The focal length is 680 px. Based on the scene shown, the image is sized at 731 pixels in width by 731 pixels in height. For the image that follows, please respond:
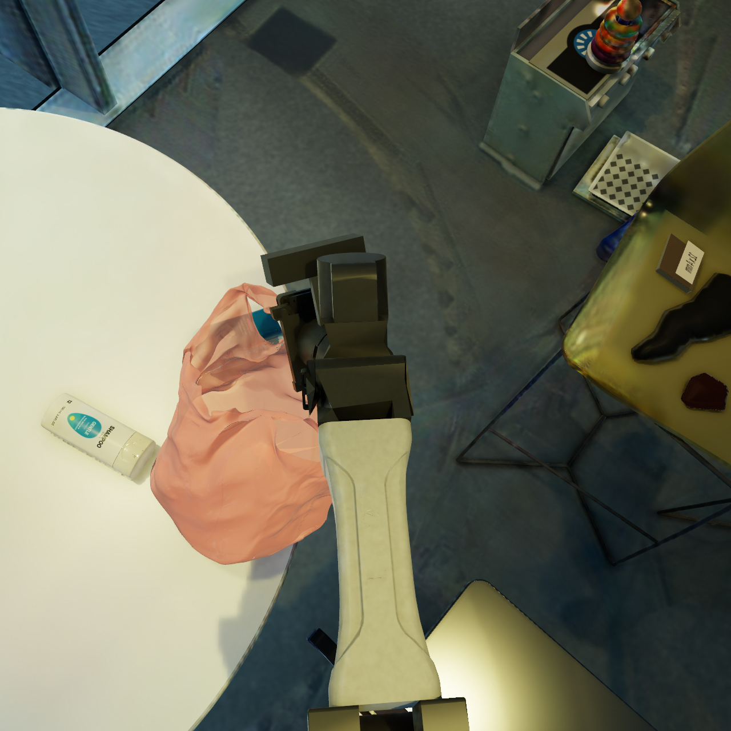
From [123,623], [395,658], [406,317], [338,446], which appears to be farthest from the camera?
[406,317]

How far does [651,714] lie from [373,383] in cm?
160.7

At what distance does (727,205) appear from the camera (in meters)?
1.261

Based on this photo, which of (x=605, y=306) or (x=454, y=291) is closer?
(x=605, y=306)

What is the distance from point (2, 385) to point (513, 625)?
0.649 meters

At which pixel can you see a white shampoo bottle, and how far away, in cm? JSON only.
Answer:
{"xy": [89, 435], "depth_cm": 73.8}

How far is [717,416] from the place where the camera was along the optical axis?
1.209 metres

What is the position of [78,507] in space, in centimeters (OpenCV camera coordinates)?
(-31.0, 15.4, 73.9)

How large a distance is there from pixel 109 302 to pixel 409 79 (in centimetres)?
181.7

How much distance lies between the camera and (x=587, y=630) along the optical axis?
1737 mm

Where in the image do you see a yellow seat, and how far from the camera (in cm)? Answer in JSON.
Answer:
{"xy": [655, 385], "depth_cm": 122.1}

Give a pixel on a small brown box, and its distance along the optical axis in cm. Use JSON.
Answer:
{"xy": [684, 269], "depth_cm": 128.2}

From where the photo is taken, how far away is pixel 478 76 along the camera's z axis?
2.360 m

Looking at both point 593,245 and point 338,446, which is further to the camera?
point 593,245

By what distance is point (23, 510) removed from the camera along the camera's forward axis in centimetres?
73.6

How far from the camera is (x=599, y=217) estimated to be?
7.157ft

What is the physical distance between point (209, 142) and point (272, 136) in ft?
0.656

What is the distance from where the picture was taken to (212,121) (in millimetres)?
2229

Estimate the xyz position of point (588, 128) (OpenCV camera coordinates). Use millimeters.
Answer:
(704, -749, 2160)

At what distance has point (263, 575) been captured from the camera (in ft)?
2.364
